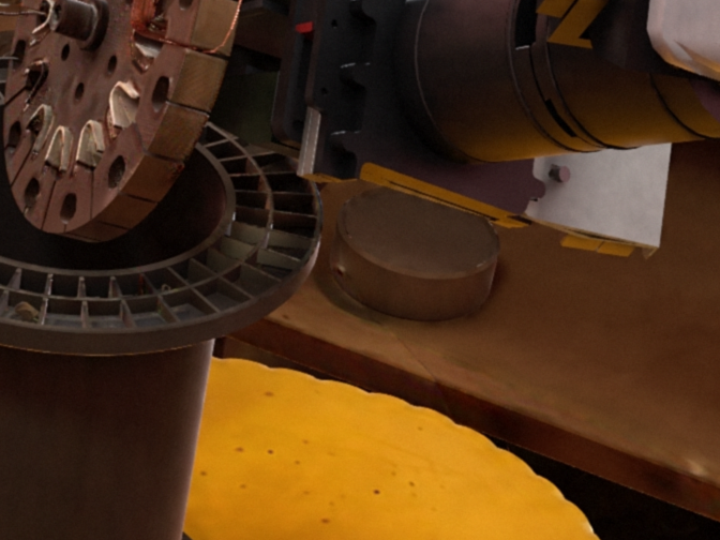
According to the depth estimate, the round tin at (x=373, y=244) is 104.8 cm from the camera.
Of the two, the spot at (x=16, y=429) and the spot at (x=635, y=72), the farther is the spot at (x=16, y=429).
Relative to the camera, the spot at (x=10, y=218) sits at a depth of 73.3 cm.
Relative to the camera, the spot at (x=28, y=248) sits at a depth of 74.3 cm.
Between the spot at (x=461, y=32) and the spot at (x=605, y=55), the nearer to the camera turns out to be the spot at (x=605, y=55).
